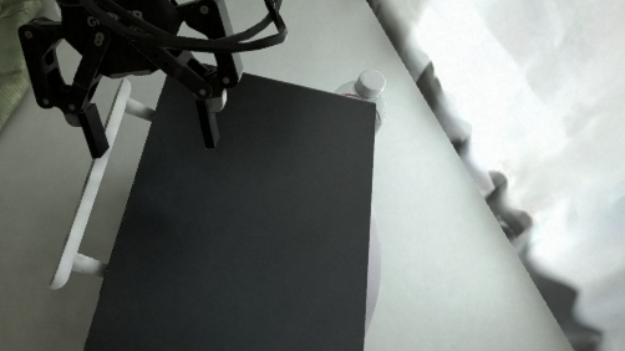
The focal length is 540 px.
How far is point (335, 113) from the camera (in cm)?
50.3
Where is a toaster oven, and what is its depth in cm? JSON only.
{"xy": [263, 235], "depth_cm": 43.3}
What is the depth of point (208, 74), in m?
0.374
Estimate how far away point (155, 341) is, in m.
0.382
